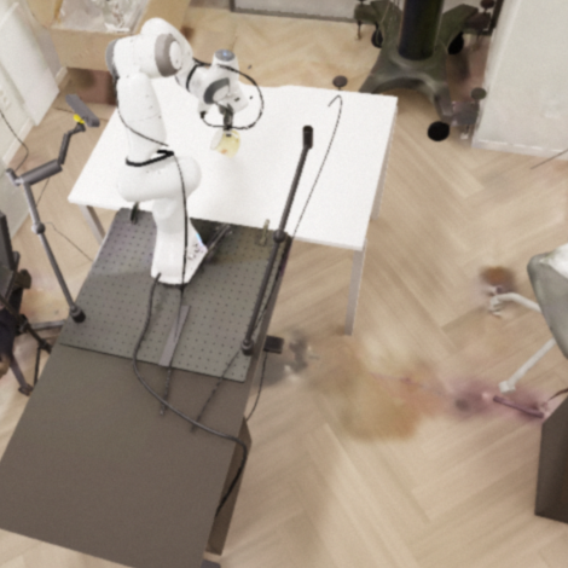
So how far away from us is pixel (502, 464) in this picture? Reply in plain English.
Pixel (502, 464) appears at a camera distance of 2.36 metres.
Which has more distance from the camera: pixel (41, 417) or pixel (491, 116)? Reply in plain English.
When pixel (491, 116) and pixel (41, 417) are compared by camera distance, the farther is pixel (491, 116).
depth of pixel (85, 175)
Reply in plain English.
The distance from the camera to pixel (85, 175) is 2.36 metres.
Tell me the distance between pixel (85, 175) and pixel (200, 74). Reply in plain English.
The straight-line distance between pixel (85, 175) and pixel (200, 74) is 0.73 metres.
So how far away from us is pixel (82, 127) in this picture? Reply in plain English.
Looking through the camera, pixel (82, 127) is about 1.94 metres away.
